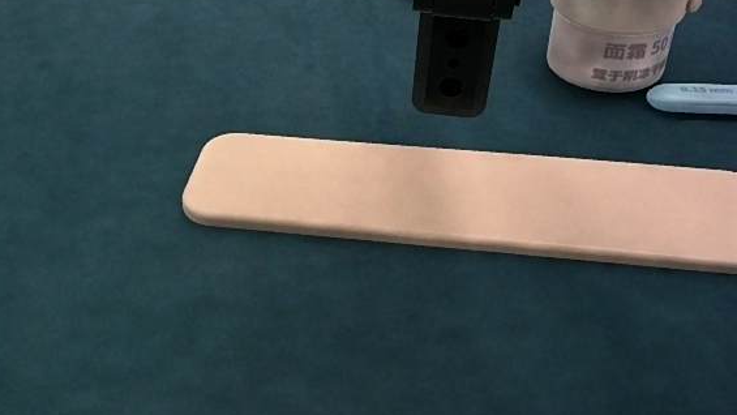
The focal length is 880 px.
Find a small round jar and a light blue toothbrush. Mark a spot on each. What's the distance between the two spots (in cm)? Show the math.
Small round jar: at (609, 68), depth: about 35.1 cm
Light blue toothbrush: at (663, 95), depth: about 34.7 cm
Difference in the image plane: about 2.3 cm
Depth difference = 35.1 - 34.7 = 0.4 cm
Straight-line distance = sqrt(difference in the image plane^2 + depth difference^2) = sqrt(2.3^2 + 0.4^2) = 2.3 cm
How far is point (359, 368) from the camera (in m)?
0.254
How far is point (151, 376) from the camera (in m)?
0.253
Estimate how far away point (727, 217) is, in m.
0.294
